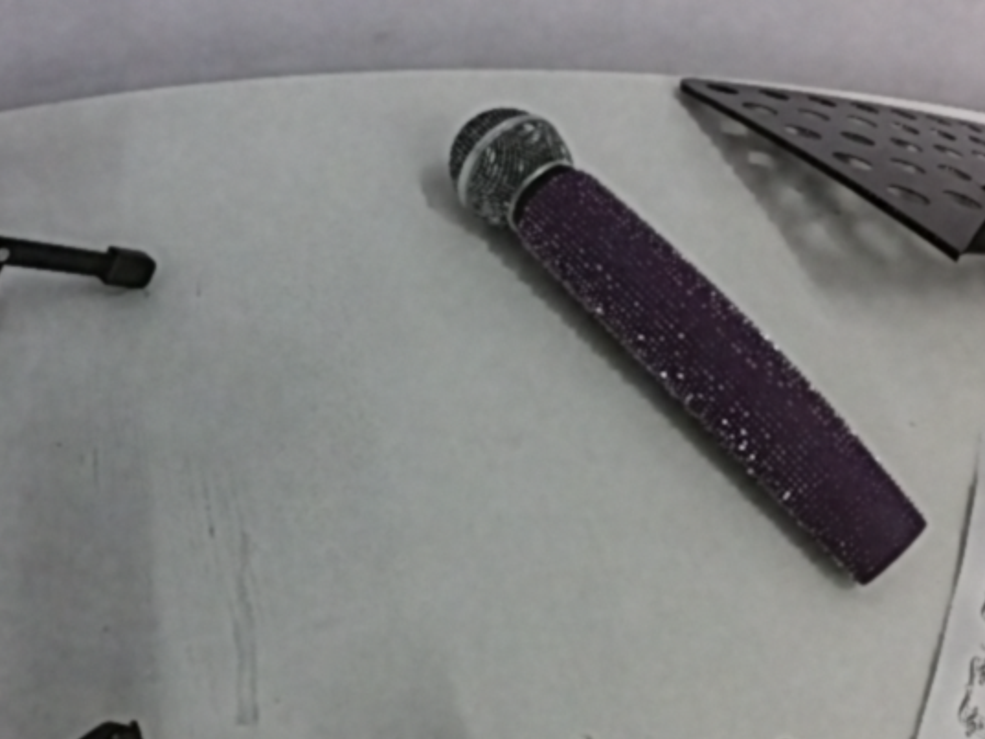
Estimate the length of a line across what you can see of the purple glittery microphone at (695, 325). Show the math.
Actual span ≈ 3.8 cm
Opposite edges: (650, 373), (725, 295)
Apparent span = √((725 - 650)² + (373 - 295)²) = 108 px
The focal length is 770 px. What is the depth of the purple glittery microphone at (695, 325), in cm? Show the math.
Distance from the camera = focal length × actual span / apparent span = 770 × 3.8 / 108 = 27.1 cm
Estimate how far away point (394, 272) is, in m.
0.301
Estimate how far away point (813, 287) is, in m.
0.334
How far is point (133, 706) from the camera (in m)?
0.180
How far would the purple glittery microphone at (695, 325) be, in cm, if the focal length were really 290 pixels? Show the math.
Distance from the camera = focal length × actual span / apparent span = 290 × 3.8 / 108 = 10.2 cm
